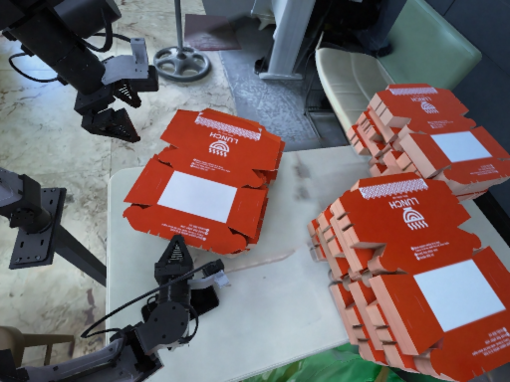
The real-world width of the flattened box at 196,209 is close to 0.302 metres.
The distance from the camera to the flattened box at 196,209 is 0.596 metres.
